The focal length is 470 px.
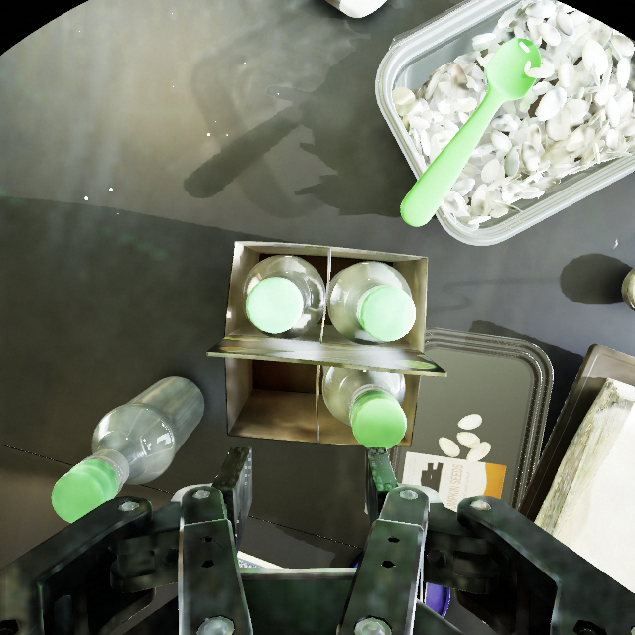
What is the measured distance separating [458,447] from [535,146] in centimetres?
23.6

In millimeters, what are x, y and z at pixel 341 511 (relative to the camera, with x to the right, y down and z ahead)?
(20, 163, 396)

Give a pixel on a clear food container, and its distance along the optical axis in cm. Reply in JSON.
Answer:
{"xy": [421, 35], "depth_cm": 29.5}

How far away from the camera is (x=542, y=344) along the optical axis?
0.384 metres

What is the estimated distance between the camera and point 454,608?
40.5cm

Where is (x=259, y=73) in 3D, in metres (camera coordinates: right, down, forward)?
(-0.045, -0.187, 0.362)

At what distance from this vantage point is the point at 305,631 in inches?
3.36

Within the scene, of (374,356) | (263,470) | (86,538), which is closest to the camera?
(86,538)

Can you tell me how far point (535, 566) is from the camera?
0.102 meters

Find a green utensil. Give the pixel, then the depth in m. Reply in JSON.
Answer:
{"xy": [505, 62], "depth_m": 0.322}

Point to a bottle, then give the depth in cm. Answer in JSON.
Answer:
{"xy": [138, 436], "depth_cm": 27.4}

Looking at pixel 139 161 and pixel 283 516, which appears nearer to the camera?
pixel 139 161

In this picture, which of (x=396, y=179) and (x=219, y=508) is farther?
(x=396, y=179)

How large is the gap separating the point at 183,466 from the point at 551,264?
1.124 feet

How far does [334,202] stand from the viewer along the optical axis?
0.372 meters

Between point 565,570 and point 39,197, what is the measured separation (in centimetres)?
41.0

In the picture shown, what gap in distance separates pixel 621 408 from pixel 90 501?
0.319 metres

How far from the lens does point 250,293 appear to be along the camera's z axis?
211 mm

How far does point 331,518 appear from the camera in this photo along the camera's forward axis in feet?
1.302

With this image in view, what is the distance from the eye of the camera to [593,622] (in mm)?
84
